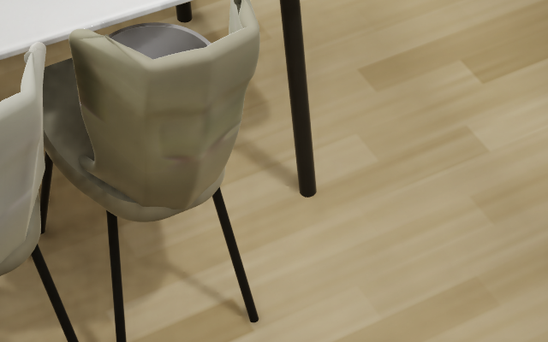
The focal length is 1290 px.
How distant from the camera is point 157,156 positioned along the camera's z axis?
214.4 cm

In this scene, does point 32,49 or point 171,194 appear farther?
point 171,194

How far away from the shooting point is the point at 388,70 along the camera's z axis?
3.24 m

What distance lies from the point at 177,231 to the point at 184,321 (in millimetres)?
245

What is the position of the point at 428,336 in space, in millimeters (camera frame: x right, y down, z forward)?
(323, 346, 2702)

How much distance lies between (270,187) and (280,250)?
0.18m

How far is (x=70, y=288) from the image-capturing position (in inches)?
108.22

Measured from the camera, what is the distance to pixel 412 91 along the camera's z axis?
319.0cm

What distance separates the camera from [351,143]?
306.4 centimetres

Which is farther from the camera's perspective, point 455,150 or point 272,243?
point 455,150

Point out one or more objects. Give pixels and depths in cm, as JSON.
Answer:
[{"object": "chair", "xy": [177, 140], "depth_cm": 211.7}]

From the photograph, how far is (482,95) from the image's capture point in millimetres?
3189

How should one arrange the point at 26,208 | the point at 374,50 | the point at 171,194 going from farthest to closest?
1. the point at 374,50
2. the point at 171,194
3. the point at 26,208

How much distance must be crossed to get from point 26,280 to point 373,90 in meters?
0.98

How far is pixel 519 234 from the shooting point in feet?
9.50

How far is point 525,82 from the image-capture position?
322.6 centimetres

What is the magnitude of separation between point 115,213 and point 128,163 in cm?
17.8

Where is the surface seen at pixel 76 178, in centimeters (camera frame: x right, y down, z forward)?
(-36.1, 1.3, 236.5)
